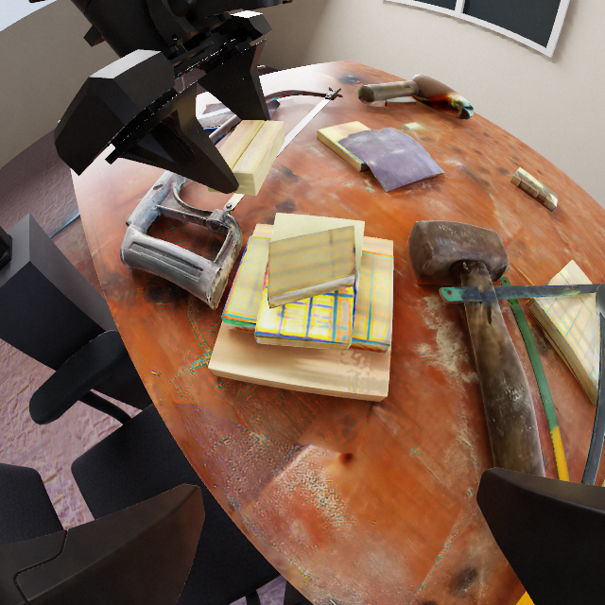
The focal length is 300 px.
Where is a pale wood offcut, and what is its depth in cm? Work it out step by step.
Location: (306, 260)
Edge pixels: (268, 275), (355, 256)
Apparent size = sqrt((355 - 268)^2 + (275 - 256)^2) = 89 px
Real size ≈ 5.5 cm
Distance = focal length * real size / apparent size = 300 * 5.5 / 89 = 18.5 cm
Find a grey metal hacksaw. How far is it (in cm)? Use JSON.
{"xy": [145, 250], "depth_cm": 23.7}
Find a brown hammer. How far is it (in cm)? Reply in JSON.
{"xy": [474, 262], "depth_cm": 21.4}
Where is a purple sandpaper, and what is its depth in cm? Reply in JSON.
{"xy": [400, 162], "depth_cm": 31.9}
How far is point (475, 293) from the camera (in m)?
0.20
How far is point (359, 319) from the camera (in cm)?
19.1
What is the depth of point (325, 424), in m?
0.19
